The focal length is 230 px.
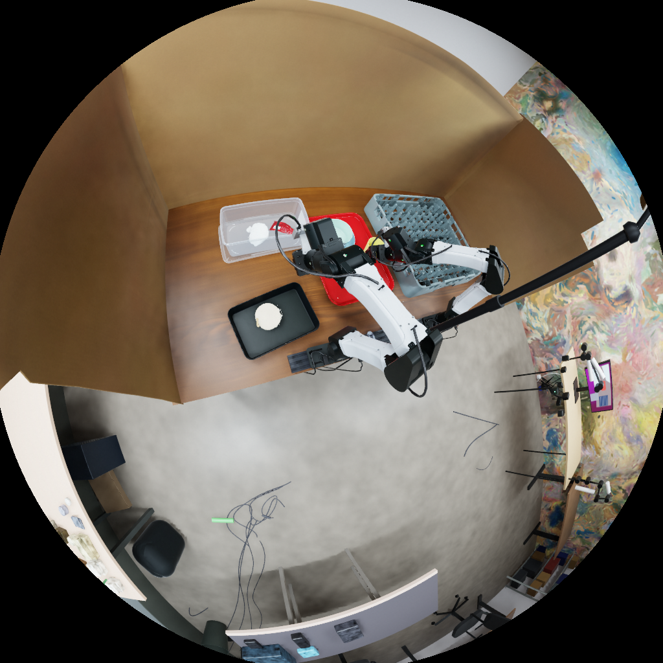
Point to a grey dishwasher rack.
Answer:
(373, 215)

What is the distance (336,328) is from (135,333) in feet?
2.11

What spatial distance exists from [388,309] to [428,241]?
0.41m

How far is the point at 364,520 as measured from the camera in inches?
54.28

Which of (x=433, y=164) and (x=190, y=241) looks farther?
(x=433, y=164)

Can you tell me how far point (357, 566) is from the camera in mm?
1045

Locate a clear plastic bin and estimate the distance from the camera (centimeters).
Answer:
(270, 209), 81.0 centimeters

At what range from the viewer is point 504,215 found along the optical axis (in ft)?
3.02

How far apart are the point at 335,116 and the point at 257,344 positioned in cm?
87.1

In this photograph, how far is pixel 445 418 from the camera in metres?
1.76

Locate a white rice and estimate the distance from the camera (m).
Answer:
[264, 313], 0.765 m

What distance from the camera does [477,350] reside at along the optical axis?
2029 millimetres

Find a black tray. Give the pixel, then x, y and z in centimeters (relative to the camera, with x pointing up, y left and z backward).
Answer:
(298, 303), at (9.7, 11.8, -81.7)

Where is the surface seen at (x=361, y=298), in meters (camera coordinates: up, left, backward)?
(0.064, -0.058, -0.443)

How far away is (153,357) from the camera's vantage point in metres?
0.51

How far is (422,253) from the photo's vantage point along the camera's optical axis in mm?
657

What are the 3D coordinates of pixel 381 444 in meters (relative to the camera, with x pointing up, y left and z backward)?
(-0.830, -0.369, -1.560)

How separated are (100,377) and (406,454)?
1877mm

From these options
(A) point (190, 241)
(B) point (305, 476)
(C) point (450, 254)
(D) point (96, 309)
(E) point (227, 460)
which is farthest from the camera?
(B) point (305, 476)

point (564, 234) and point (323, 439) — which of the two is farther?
point (323, 439)

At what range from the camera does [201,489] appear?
1145 millimetres
